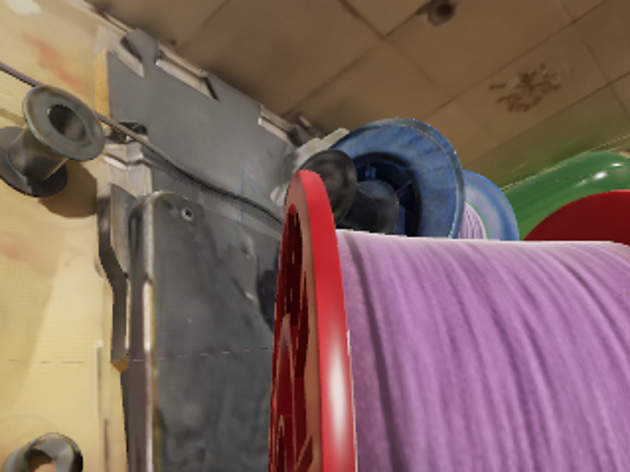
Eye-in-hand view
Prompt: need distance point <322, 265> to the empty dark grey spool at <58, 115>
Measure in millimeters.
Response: About 341 millimetres.

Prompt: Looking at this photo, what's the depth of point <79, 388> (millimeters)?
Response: About 349 millimetres.

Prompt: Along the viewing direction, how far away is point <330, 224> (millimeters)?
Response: About 112 millimetres.

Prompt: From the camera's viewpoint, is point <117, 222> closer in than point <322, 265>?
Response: No.

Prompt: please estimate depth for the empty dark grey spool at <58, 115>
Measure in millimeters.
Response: About 385 millimetres.

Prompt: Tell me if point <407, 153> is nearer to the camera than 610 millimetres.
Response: Yes.

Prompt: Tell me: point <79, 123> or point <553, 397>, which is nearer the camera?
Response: Point <553, 397>.

